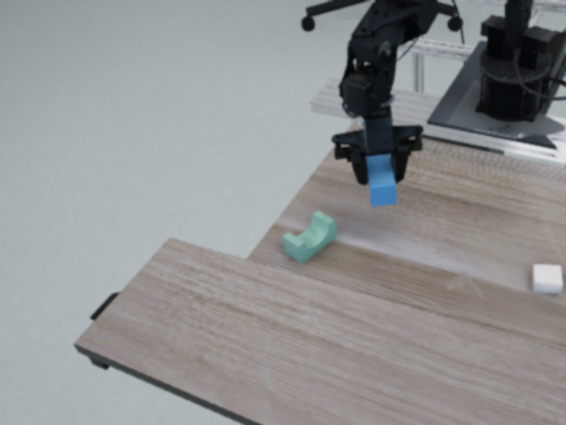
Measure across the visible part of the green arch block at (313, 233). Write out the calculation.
True size ≈ 7.2 cm
Edge pixels: (286, 254), (333, 219)
Size in the image = √((333 - 286)² + (254 - 219)²) = 59 px
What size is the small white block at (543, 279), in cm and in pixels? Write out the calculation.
True size ≈ 3.2 cm
Edge pixels: (532, 279), (561, 279)
Size in the image = 561 - 532 = 29 px
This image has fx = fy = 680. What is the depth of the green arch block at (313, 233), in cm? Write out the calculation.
Depth = focal length × true size / size in the image = 680 × 7.2 / 59 = 83.0 cm
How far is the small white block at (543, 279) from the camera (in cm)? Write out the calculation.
Depth = focal length × true size / size in the image = 680 × 3.2 / 29 = 75.0 cm
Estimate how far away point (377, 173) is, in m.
0.78
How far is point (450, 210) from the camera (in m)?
0.86
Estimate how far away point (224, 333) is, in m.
0.59
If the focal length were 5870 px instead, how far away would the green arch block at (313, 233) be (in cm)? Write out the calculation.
Depth = focal length × true size / size in the image = 5870 × 7.2 / 59 = 716.3 cm
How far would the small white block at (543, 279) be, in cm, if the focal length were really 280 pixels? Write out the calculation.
Depth = focal length × true size / size in the image = 280 × 3.2 / 29 = 30.9 cm
